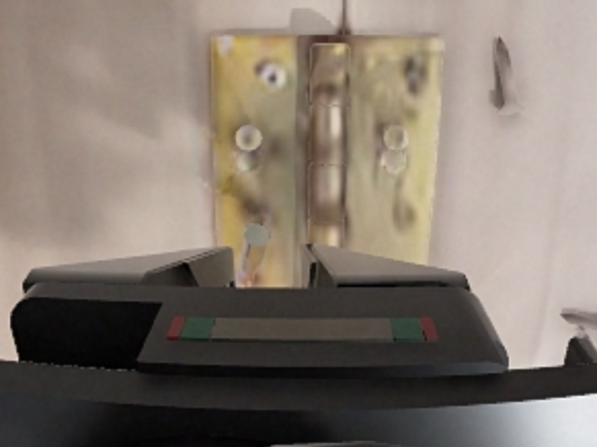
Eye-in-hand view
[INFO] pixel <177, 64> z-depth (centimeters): 19.0
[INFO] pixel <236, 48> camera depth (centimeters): 18.5
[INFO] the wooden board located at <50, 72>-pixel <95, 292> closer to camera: pixel <95, 292>
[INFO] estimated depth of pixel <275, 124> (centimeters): 19.4
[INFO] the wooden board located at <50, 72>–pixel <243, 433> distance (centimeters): 16.8
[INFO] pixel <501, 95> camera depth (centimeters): 19.3
